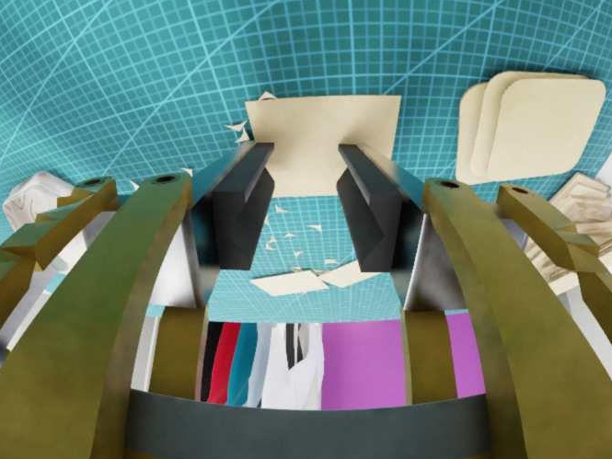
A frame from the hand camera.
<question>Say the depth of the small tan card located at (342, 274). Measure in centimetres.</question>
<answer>23.5</answer>
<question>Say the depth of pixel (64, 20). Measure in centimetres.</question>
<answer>6.8</answer>
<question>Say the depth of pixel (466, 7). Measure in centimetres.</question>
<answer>7.2</answer>
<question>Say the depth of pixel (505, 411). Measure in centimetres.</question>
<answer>1.4</answer>
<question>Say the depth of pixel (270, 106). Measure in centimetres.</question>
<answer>11.0</answer>
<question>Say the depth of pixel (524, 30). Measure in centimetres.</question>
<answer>7.4</answer>
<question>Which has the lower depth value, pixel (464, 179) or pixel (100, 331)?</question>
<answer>pixel (100, 331)</answer>
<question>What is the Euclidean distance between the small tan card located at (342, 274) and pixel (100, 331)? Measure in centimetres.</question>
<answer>22.3</answer>
